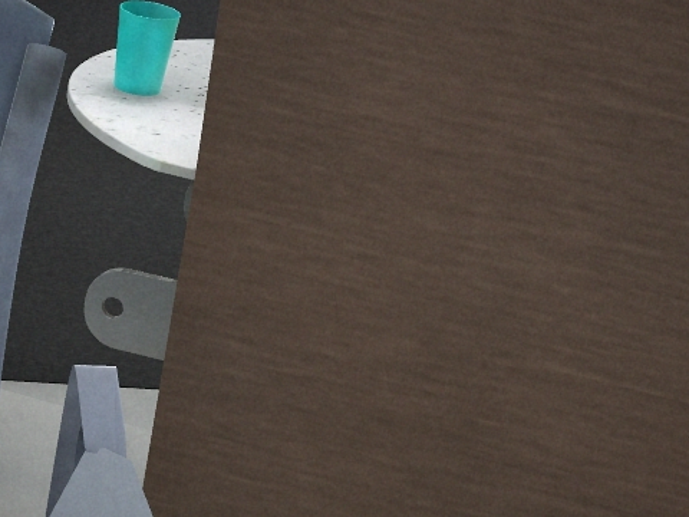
In camera coordinates, the teal cup @ 135,69 has a depth of 10 ft.
Of point 226,514 and point 65,134, the one nearer the lens is point 226,514.
The camera sees point 497,408 at a depth of 9 ft.
Point 484,424 has a depth from the camera of 9 ft.
